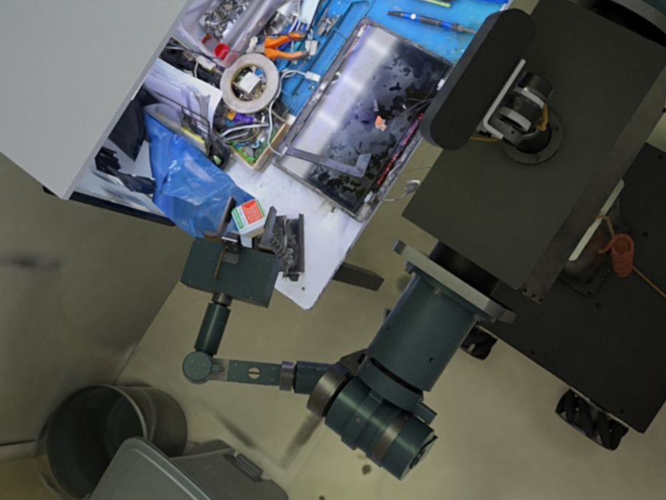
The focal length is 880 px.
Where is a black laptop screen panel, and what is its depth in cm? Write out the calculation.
Location: (346, 116)
Endpoints: (326, 201), (424, 47)
Apparent size = sqrt((424 - 326)^2 + (201 - 47)^2) = 183 px
Physical size ≈ 34.6 cm
Depth = focal length * physical size / apparent size = 880 * 34.6 / 183 = 166.4 cm
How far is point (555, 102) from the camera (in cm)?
99.3
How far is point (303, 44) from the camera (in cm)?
176.0
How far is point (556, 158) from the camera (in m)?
0.981
